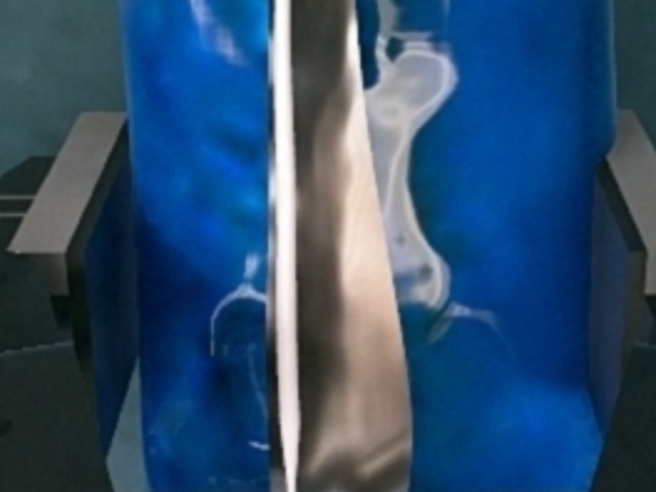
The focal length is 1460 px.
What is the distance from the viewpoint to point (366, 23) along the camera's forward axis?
0.410 ft

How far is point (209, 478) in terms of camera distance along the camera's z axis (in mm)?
139

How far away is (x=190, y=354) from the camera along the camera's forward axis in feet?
0.443

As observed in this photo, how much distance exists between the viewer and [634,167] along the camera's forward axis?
0.138 meters

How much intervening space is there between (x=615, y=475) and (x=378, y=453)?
2.19 inches

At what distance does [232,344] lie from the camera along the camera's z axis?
0.134 m

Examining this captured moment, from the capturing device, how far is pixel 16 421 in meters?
0.089

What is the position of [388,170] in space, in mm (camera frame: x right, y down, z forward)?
(5, -7, 129)

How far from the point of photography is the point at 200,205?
131 millimetres

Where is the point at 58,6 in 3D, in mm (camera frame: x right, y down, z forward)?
(-34, -30, 183)

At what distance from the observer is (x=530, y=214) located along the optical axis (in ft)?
0.439

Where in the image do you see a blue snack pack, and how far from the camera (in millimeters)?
(304, 100), 126 millimeters
